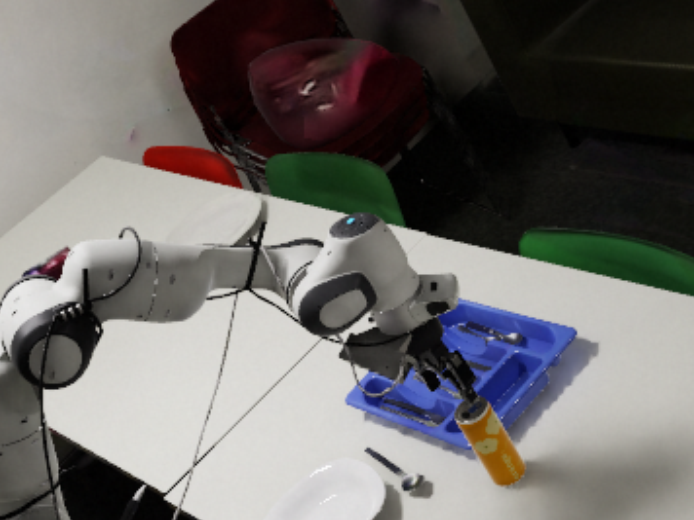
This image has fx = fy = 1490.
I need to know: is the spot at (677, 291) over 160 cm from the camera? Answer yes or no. yes
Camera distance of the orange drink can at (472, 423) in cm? 223 cm
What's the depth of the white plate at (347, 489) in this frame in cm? 246 cm
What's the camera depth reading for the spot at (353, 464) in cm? 246 cm
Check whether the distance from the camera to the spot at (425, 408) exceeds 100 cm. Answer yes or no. yes
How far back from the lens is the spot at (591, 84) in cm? 401 cm
